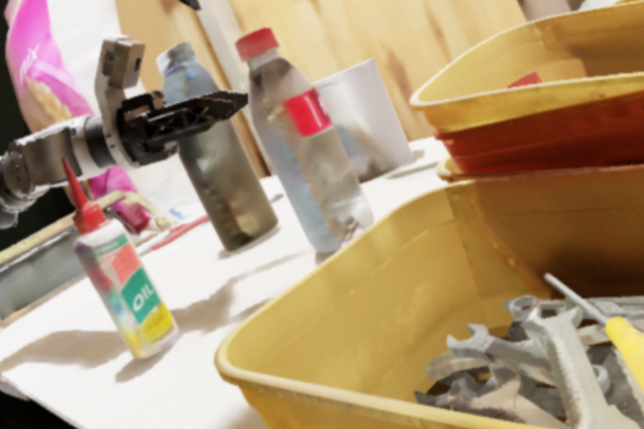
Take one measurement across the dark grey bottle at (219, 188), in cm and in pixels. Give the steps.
Real span: about 6.9 cm
Opposite edges: (199, 198), (255, 172)
Span in pixels = sqrt((255 - 199)^2 + (198 - 172)^2) = 62 px
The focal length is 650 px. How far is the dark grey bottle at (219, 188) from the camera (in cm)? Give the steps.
Depth = focal length * real span / span in pixels = 650 * 6.9 / 62 = 72.3 cm
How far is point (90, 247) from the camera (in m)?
0.47
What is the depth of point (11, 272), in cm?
100.9
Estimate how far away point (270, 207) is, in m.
0.73
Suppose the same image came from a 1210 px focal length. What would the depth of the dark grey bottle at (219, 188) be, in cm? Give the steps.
Depth = focal length * real span / span in pixels = 1210 * 6.9 / 62 = 134.7 cm
